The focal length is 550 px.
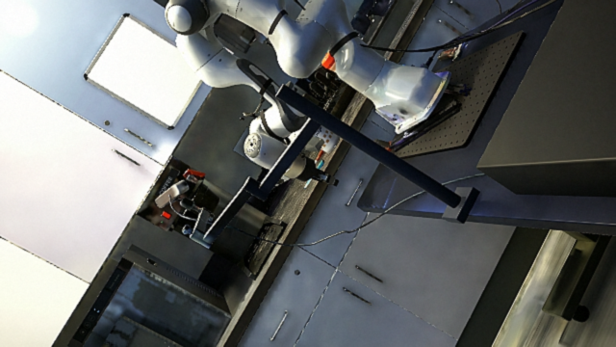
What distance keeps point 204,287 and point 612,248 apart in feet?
4.63

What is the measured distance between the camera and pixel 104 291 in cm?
172.0

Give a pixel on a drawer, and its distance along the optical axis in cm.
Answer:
[270, 315], 178.5 cm

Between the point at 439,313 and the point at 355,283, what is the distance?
0.33m

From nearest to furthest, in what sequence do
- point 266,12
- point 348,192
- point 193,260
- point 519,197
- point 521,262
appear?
point 519,197
point 266,12
point 348,192
point 521,262
point 193,260

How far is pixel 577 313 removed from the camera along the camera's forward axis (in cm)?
165.0

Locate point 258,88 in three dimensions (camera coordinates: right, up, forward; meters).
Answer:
(-0.138, 0.237, 1.524)

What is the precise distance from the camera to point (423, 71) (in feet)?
4.47

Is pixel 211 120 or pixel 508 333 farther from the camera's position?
pixel 211 120

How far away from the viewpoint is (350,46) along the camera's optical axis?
1393 millimetres

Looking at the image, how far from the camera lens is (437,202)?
116.1 centimetres

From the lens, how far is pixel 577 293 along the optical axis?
1638 mm

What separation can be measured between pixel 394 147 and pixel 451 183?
0.41 meters

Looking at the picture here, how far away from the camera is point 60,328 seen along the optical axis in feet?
6.20

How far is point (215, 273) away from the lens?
2.33 meters

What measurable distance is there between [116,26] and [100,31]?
60 mm

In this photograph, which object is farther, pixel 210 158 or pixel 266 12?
pixel 210 158

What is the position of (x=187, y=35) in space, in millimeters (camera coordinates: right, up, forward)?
(-315, 360, 1430)
